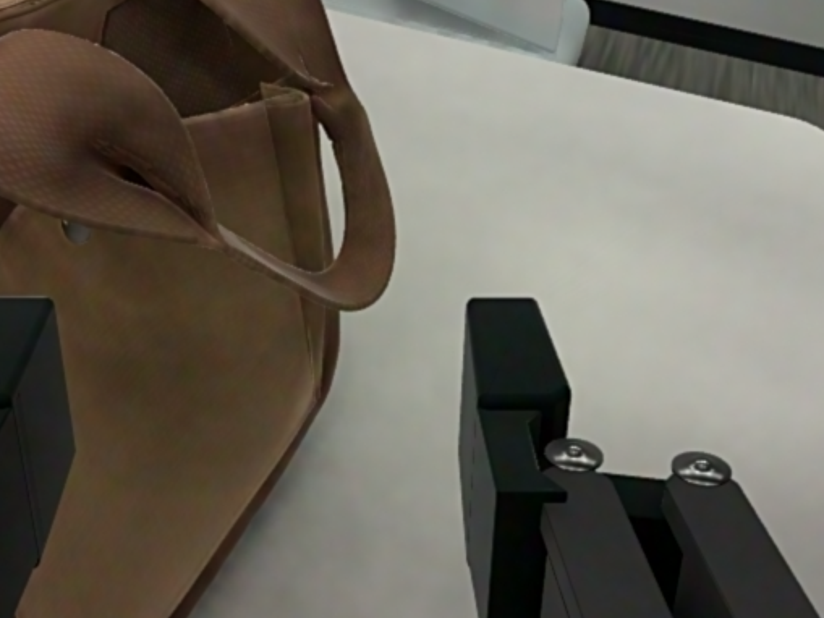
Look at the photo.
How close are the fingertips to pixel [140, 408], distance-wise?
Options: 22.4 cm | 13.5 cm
22.4 cm
